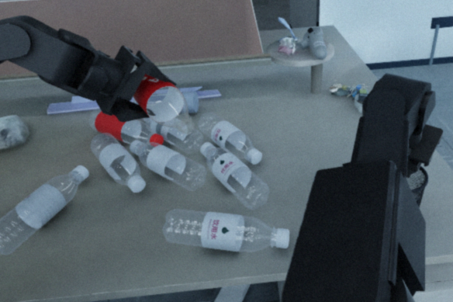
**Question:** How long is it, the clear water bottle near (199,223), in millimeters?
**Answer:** around 188 millimetres

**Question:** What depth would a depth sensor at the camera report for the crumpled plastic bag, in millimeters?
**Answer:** around 947 millimetres

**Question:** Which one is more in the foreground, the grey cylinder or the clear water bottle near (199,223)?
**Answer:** the clear water bottle

